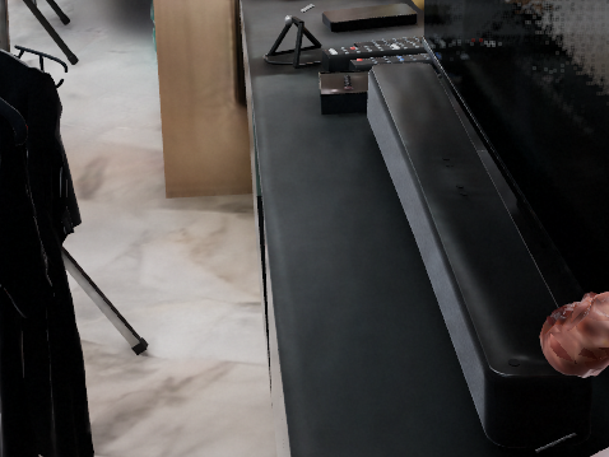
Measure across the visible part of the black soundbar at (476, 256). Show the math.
True span ~ 11.0 cm
Endpoints: (428, 274), (523, 239)
Span in the image = sqrt((523 - 428)**2 + (274 - 239)**2) = 101 px
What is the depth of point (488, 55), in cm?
159.8
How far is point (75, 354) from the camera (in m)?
1.89
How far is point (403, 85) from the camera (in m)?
1.77
